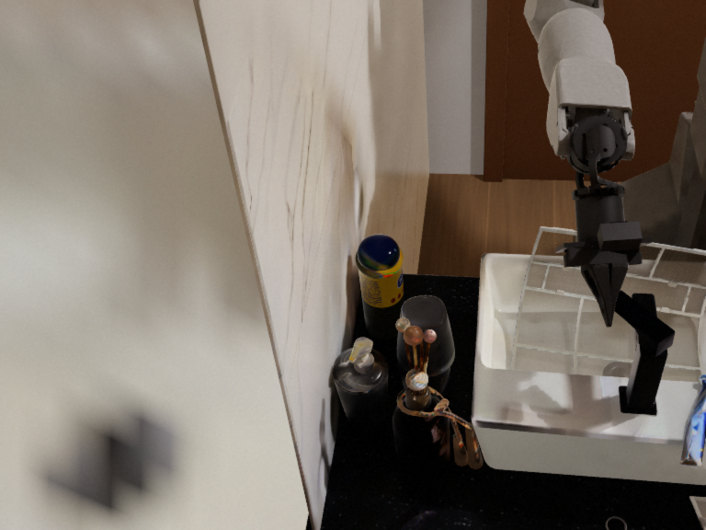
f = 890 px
I'd like the distance from the camera to the tap lever @ x=644, y=324. [cm] Tell me briefly.
106.3 cm, roughly.
What is the direct line distance between the black tap @ x=639, y=384 and the tap lever @ x=644, y=324 (cm)? Answer in a sentence.
I'd say 9.1 cm.
Camera distance of the black tap @ x=639, y=384 (cm)? Tell me briefly.
Depth: 111.0 cm.
What distance is there between the reed diffuser bottle @ x=429, y=443 and the grey soap dispenser @ x=365, y=413 (cm)? Answer in a sentence.
It comes to 12.0 cm.
Could you check if the grey soap dispenser @ x=365, y=413 is closer to the camera than 80 cm? True or false?
False
So how far away from us is the reed diffuser bottle @ x=429, y=443 in this picture (cm)? Answer in a sentence.
The depth is 119.8 cm.
Point x=539, y=94 vs point x=427, y=397: how much deeper into the scene is the first (cm)? Answer in a sentence.
I'd say 139.9 cm.
Let me know whether point x=323, y=120 is farther from the camera than 260 cm. True or false?
False
